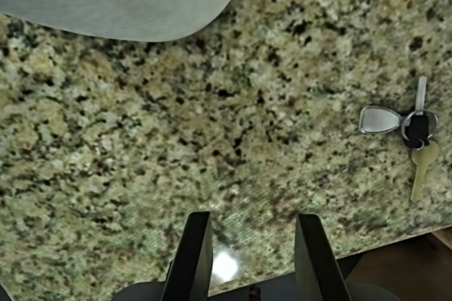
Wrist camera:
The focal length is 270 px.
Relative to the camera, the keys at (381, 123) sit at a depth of 21.2 centimetres.
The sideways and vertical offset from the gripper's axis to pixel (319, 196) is 6.0 centimetres right and 5.9 centimetres down.
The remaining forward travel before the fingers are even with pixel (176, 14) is 5.0 centimetres.
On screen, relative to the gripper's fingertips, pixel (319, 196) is higher.
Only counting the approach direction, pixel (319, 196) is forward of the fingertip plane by 12.7 centimetres.
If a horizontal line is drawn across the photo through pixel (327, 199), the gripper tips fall below it.
